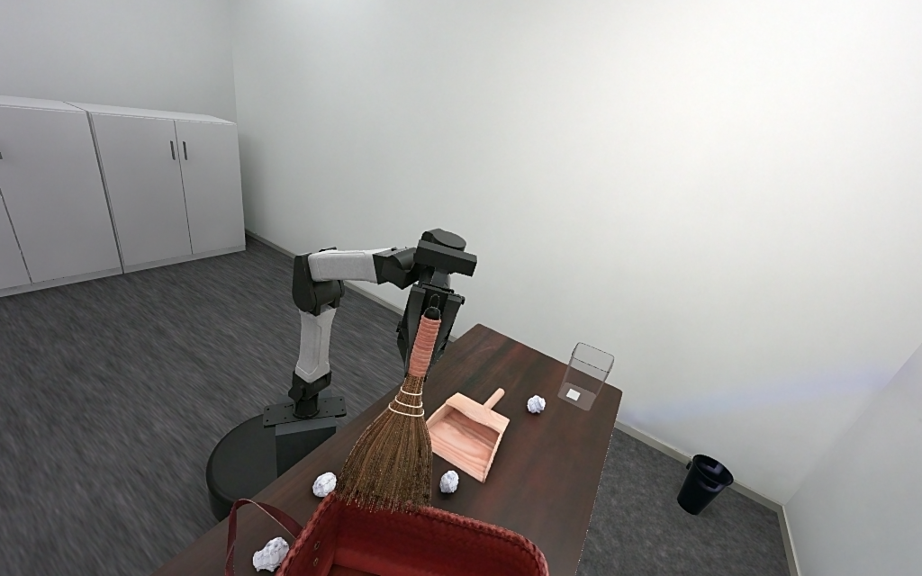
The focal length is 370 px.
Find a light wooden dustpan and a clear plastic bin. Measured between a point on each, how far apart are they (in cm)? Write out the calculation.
Light wooden dustpan: pixel (467, 448), depth ≈ 95.1 cm
Clear plastic bin: pixel (587, 379), depth ≈ 113.3 cm
Offset across the image ≈ 39.4 cm
Depth offset = 113.3 - 95.1 = 18.2 cm
Distance = √(offset across the image² + depth offset²) = √(39.4² + 18.2²) = 43.4 cm
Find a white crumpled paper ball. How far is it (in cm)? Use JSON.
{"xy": [266, 557], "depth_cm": 62.5}
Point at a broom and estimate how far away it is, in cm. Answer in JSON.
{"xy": [392, 471], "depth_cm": 53.9}
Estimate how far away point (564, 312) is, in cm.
217.5
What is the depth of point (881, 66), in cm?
129.0
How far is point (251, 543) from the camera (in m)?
0.678
